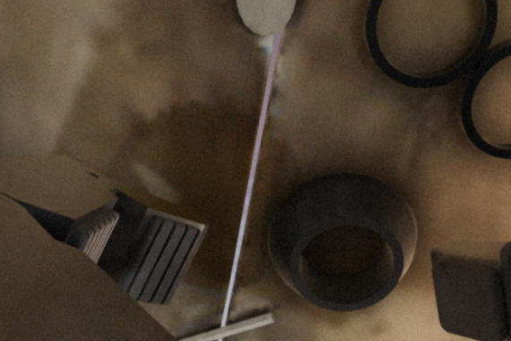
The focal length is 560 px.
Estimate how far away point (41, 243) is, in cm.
6.7
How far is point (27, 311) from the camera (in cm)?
4.9
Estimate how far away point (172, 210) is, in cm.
13.6
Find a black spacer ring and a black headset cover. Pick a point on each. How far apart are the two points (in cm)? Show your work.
Black spacer ring: pixel (507, 153), depth: about 16.7 cm
Black headset cover: pixel (320, 212), depth: about 16.8 cm
Offset in the image plane: about 5.8 cm
Depth offset = 16.8 - 16.7 = 0.1 cm
Total distance = sqrt(offset in the image plane^2 + depth offset^2) = sqrt(5.8^2 + 0.1^2) = 5.8 cm
